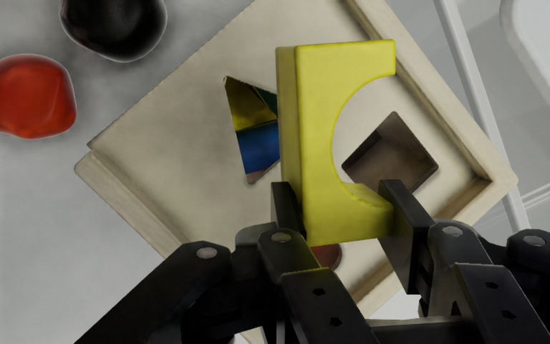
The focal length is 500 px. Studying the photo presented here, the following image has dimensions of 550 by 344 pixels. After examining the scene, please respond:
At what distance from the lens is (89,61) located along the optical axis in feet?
1.065

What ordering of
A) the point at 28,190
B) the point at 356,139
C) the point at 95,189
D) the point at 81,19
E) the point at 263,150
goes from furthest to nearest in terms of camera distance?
the point at 28,190 > the point at 263,150 > the point at 81,19 > the point at 356,139 > the point at 95,189

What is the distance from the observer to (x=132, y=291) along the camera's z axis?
0.103 metres

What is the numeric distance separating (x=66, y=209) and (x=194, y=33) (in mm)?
148

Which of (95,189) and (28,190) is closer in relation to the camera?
(95,189)

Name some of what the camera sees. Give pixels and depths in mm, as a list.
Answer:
- yellow arch block (314, 97): 140 mm

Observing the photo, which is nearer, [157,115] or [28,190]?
[157,115]

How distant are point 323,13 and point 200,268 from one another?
0.453 feet

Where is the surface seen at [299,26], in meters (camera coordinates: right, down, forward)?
(0.010, -0.061, 0.210)

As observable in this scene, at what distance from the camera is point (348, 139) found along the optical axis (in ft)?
0.728

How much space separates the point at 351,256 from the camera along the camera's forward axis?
0.233 metres

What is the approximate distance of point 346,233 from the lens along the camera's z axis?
0.152 m

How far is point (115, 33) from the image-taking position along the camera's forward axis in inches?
10.81

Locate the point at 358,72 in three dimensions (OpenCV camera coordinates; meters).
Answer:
(0.024, -0.028, 0.141)

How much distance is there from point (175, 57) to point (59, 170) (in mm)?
110

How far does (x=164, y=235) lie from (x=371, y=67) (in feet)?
0.371

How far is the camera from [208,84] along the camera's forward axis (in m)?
0.210

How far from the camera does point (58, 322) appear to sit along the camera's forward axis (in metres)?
0.355
